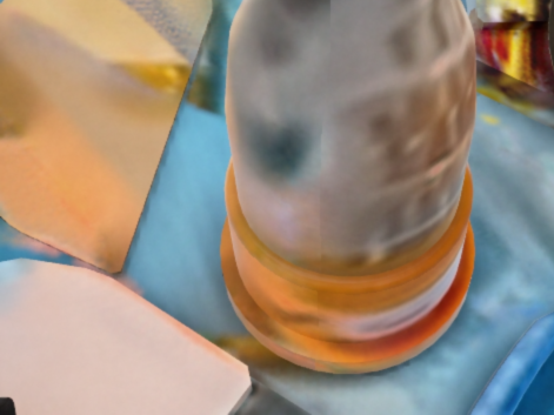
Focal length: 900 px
The straight-line distance between the gripper tips and the long blue rod at (506, 380) is 0.08 m.
The left/right gap between the gripper fingers and the flat tan-orange card at (67, 144) measures 0.07 m left.
Measured from the fingertips, the spot at pixel (469, 176) is 0.08 m away.
The approach depth from the fingertips to the flat tan-orange card at (67, 144) is about 0.12 m.
